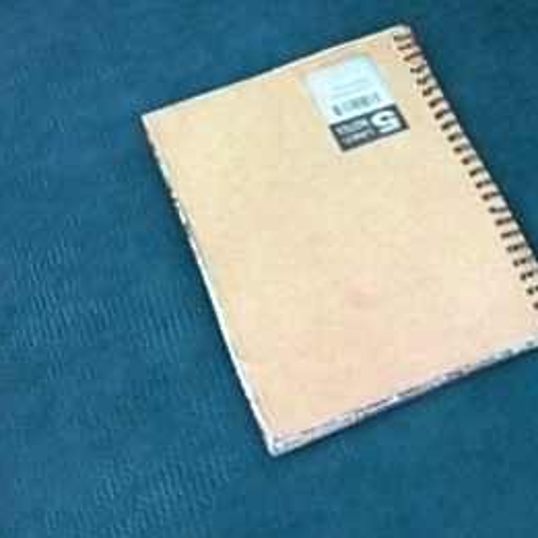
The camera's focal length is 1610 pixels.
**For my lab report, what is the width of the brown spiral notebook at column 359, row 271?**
14.9 cm

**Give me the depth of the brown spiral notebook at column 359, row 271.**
77.5 cm

